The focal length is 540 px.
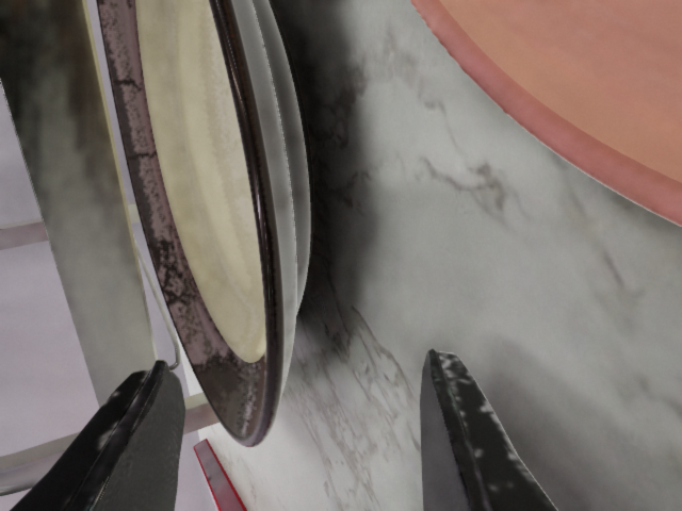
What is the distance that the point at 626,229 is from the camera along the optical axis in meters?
0.07

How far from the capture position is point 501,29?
0.231 feet

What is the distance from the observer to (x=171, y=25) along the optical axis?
239mm

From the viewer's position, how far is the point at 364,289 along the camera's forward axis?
0.494 ft

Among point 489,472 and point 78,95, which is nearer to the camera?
point 489,472

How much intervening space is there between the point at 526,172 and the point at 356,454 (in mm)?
131

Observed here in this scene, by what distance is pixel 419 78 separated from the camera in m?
0.11

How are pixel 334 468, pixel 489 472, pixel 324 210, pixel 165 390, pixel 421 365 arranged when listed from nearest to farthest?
pixel 489 472
pixel 165 390
pixel 421 365
pixel 324 210
pixel 334 468

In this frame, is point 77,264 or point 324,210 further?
point 77,264

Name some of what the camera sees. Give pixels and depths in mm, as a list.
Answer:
- cream plate (227, 133): 207 mm
- silver metal dish rack (97, 212): 211 mm

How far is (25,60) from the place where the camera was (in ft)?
0.57

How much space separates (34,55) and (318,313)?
126 mm

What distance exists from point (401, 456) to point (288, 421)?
0.11 meters

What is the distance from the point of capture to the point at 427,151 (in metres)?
0.11

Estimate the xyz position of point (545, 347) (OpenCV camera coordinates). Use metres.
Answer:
(0.036, 0.016, 0.093)

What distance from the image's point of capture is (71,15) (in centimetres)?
17.4

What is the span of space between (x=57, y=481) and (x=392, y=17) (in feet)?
0.33

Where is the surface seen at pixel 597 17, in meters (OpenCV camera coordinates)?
(0.030, -0.028, 0.063)
